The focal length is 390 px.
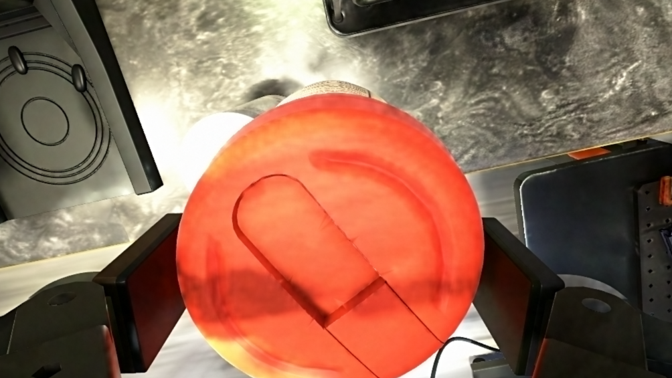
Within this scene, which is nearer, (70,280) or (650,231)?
(70,280)

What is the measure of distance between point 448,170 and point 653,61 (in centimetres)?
47.7

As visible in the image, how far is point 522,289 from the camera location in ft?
0.250

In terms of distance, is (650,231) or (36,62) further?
(650,231)

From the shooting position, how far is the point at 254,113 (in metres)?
0.291

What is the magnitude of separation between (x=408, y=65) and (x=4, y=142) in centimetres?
46.5

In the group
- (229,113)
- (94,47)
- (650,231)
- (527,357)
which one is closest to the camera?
(527,357)

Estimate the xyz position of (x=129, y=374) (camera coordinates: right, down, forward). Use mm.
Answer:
(-857, 770, 1639)

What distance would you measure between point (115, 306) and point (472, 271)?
73mm

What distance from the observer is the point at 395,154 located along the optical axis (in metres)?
0.079

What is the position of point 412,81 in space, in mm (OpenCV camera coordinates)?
(84, -117, 429)

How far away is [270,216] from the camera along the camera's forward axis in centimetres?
8.4

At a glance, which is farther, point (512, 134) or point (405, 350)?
point (512, 134)

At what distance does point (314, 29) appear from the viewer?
41.6 centimetres

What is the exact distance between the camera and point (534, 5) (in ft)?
1.321

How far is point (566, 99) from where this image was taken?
0.430 m

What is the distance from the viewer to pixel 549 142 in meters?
0.445

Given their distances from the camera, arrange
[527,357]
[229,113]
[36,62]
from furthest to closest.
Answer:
[36,62] → [229,113] → [527,357]

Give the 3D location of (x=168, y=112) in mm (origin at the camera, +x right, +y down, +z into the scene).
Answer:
(-190, -87, 447)

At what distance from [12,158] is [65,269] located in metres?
1.271

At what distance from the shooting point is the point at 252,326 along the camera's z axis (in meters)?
0.090

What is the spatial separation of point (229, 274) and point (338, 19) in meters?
0.334

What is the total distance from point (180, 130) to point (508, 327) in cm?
43.9
